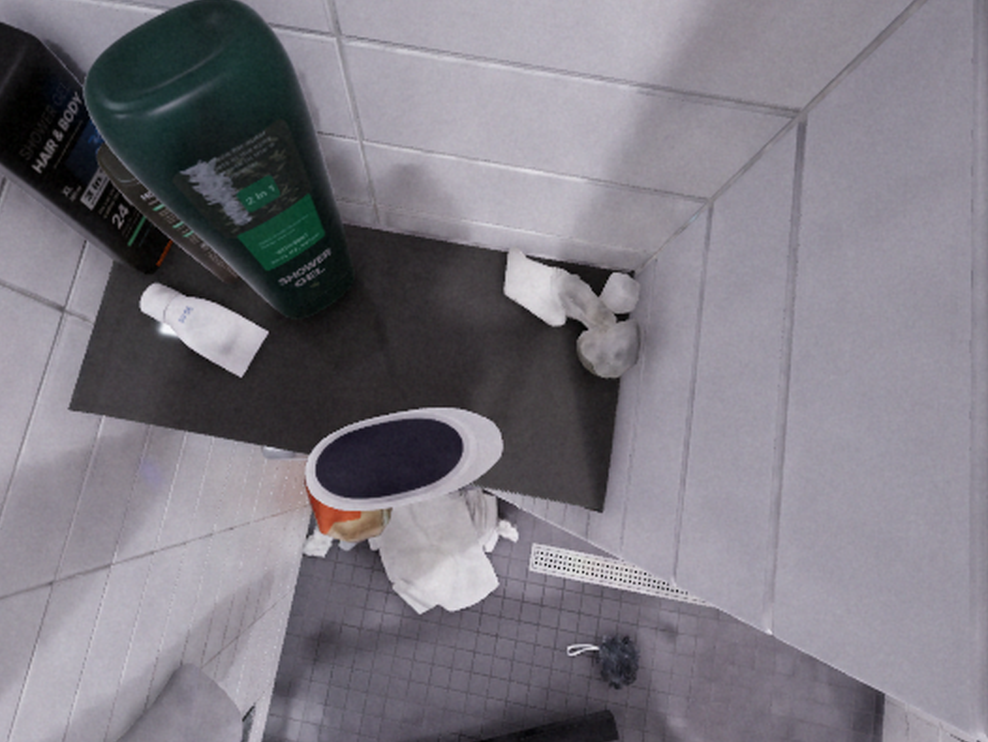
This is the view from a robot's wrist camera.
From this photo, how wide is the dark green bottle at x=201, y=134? ~3.2 in
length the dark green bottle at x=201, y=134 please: ~7.5 in
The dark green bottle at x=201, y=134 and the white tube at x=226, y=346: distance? ~8.7 in
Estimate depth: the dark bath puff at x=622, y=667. ~44.6 in
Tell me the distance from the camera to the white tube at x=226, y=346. ~15.2 in
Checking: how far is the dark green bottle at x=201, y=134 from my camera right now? ~7.4 in
